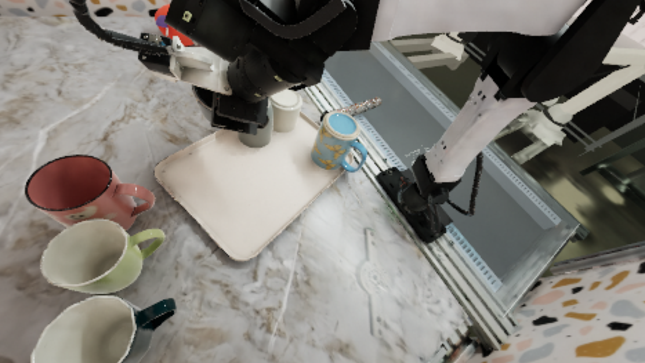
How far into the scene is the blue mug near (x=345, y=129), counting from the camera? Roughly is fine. 20 inches.
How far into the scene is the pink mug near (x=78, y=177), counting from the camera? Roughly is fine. 14 inches.
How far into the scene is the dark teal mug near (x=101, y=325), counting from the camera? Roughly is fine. 12 inches.
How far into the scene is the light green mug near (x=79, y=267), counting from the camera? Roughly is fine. 13 inches.
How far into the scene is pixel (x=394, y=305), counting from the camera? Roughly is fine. 18 inches.
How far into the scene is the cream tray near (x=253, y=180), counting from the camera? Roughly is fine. 20 inches.
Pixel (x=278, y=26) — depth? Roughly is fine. Pixel (x=278, y=26) sits about 7 inches away.
